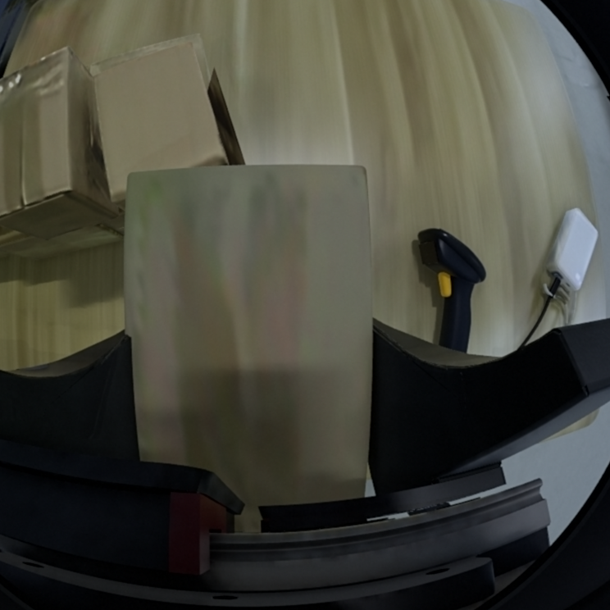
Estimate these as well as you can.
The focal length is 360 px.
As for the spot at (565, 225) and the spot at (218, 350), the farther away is the spot at (565, 225).
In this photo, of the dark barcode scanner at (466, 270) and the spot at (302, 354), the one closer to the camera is the spot at (302, 354).
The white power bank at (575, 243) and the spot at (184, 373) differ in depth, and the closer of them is the spot at (184, 373).
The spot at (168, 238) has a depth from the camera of 0.105 m.
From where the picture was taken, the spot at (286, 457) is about 0.112 m away.
